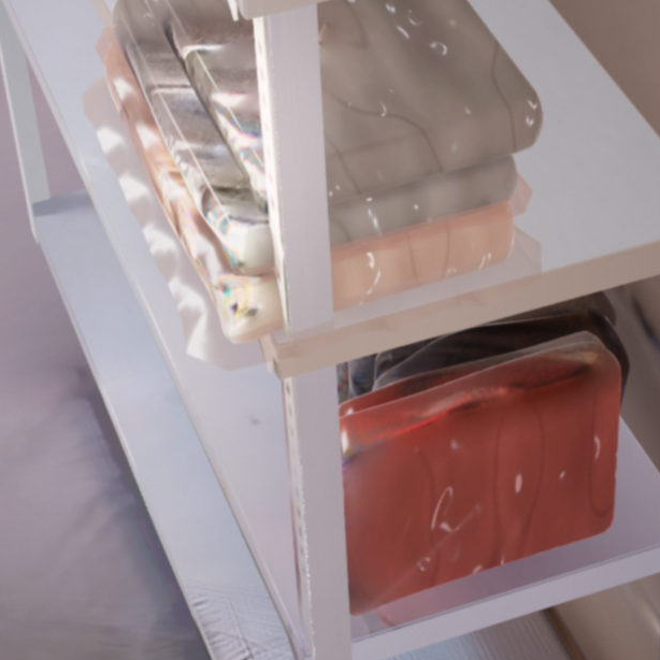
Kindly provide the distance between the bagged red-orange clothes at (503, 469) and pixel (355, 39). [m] Around 0.44m.
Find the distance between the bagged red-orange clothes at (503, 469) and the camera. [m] Estimated at 2.06m.
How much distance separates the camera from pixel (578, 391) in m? It's roughly 2.02m from the lens.
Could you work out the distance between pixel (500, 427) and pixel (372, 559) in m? I'd say 0.18m.
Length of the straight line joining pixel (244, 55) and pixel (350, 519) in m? Estimated: 0.44m.
